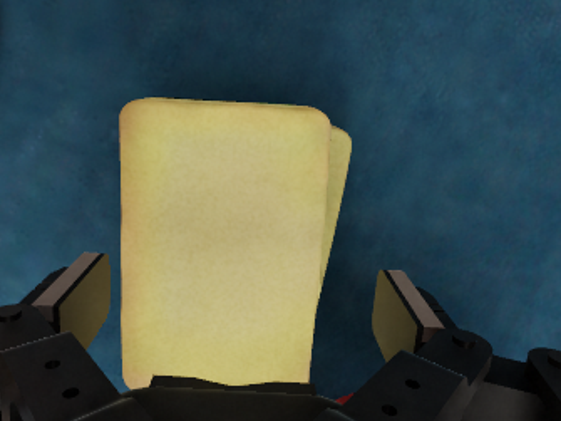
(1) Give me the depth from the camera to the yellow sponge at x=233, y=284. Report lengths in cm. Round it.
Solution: Around 17 cm
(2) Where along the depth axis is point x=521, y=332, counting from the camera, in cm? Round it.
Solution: Around 25 cm
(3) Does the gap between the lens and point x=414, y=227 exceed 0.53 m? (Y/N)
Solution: N
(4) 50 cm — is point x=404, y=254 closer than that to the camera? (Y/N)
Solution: Y
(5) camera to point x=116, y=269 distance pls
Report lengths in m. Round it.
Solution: Around 0.23 m
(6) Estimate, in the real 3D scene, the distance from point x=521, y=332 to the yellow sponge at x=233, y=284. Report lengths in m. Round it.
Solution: Around 0.16 m
